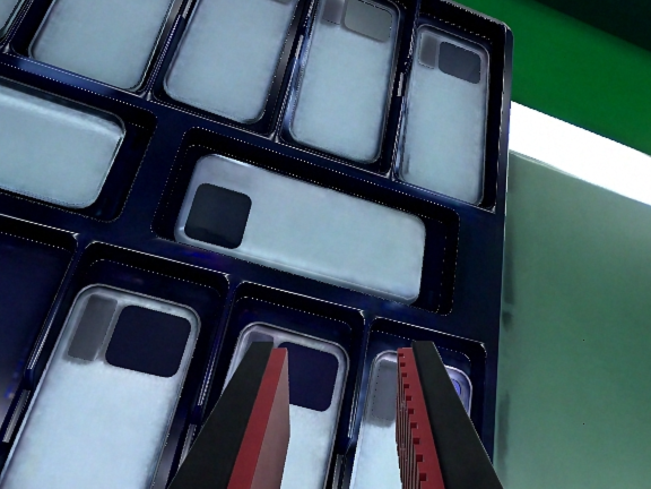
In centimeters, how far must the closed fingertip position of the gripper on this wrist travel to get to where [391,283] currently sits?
17.5

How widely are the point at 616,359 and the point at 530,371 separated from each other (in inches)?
2.78

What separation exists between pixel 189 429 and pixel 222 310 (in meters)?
0.052

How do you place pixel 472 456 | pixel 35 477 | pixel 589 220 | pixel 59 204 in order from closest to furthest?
pixel 472 456 < pixel 35 477 < pixel 59 204 < pixel 589 220

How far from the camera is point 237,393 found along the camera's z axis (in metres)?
0.096

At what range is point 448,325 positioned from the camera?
280mm

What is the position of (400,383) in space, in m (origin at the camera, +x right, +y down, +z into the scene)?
(0.015, 0.027, 0.105)

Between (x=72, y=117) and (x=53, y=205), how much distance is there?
48 mm

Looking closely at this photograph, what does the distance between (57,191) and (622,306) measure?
361mm

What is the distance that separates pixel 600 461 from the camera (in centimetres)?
32.9

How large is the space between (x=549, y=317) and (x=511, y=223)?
0.226 ft

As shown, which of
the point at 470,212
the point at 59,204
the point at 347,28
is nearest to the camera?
the point at 59,204

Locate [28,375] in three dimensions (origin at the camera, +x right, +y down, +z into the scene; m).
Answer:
(-0.117, 0.052, 0.225)

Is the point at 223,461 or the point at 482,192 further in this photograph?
the point at 482,192

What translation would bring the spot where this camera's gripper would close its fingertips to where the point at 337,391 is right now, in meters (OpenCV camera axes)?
(0.002, 0.038, 0.148)

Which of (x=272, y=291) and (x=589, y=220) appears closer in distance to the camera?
(x=272, y=291)

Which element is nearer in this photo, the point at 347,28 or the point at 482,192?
the point at 482,192

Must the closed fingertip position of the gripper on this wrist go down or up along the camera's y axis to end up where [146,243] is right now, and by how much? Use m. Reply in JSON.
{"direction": "up", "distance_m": 0.032}

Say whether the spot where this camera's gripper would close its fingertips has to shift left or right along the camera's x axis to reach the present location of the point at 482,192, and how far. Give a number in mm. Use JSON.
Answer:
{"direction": "right", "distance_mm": 91}

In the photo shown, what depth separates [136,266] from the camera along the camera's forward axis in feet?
0.856

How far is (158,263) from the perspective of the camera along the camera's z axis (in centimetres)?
25.6

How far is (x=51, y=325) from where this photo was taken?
23.1cm

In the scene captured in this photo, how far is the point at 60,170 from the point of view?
268 millimetres

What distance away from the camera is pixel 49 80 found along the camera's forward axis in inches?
10.73

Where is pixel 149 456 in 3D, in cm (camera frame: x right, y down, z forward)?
(-7.3, 8.8, 23.2)

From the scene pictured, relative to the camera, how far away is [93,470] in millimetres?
225

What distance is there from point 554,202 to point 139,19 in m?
0.300
